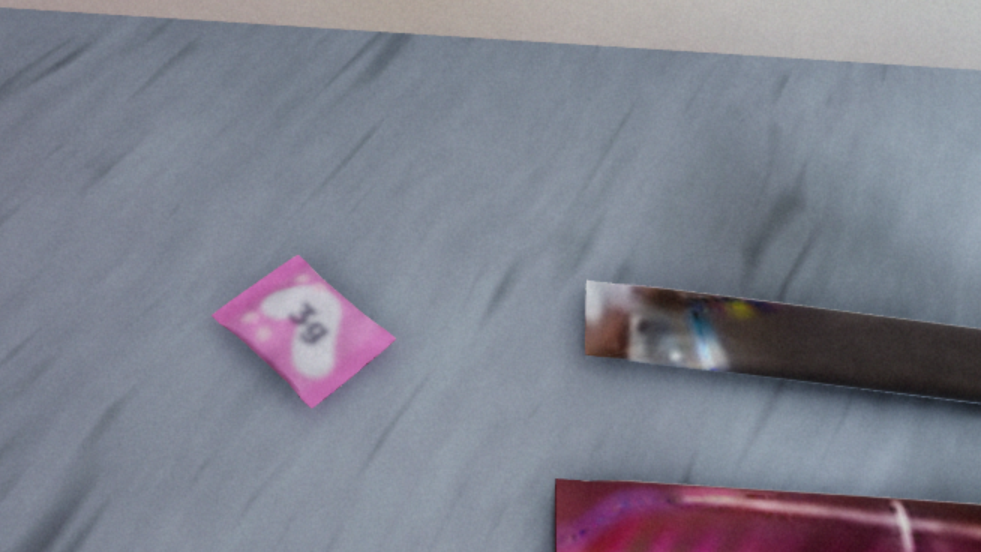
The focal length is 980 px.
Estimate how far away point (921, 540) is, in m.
0.21
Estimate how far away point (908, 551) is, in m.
0.21
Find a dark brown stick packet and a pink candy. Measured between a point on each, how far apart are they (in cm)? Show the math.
Dark brown stick packet: at (950, 363), depth ≈ 24.2 cm
Pink candy: at (303, 317), depth ≈ 22.7 cm
Difference in the image plane ≈ 15.7 cm
Depth difference = 24.2 - 22.7 = 1.5 cm
Total distance = √(difference in the image plane² + depth difference²) = √(15.7² + 1.5²) = 15.8 cm
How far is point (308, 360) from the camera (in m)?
0.22
